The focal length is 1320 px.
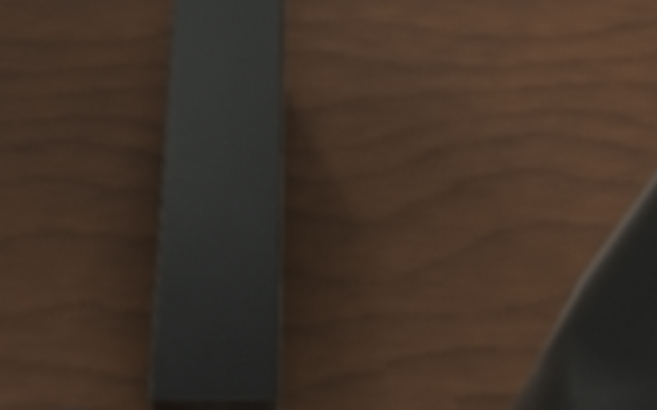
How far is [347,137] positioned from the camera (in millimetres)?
176

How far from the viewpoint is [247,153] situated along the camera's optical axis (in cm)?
14.5

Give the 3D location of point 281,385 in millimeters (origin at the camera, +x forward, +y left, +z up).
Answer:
(158, 6, -22)

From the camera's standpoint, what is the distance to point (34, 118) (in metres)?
0.176

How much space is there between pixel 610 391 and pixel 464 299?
0.140 m

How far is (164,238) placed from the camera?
5.49 inches

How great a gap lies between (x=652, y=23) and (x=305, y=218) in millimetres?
59

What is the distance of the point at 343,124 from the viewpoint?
178mm

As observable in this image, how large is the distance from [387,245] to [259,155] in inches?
1.17

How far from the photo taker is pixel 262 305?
13.6 centimetres

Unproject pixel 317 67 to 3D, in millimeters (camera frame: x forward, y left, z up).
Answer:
(182, 1, 19)

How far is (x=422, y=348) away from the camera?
0.161 m

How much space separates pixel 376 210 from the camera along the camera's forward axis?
0.171 meters

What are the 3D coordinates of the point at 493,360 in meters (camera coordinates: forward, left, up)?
(0.161, -0.020, -0.019)

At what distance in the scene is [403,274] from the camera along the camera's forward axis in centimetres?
16.6
